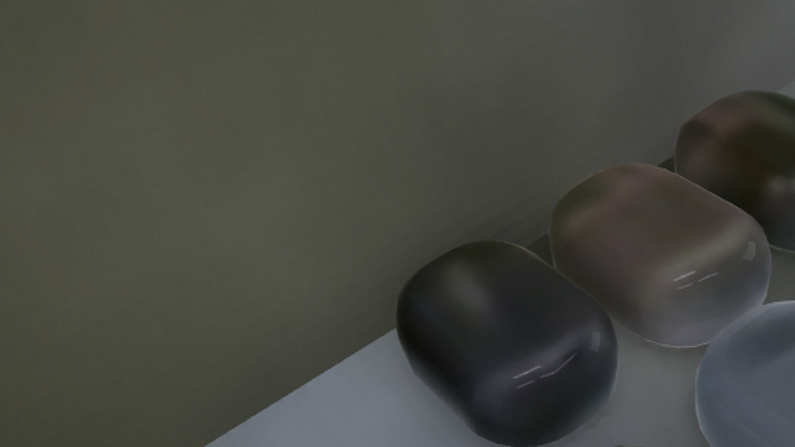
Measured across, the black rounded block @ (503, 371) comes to 11 cm.
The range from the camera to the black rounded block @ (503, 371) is 41 cm.
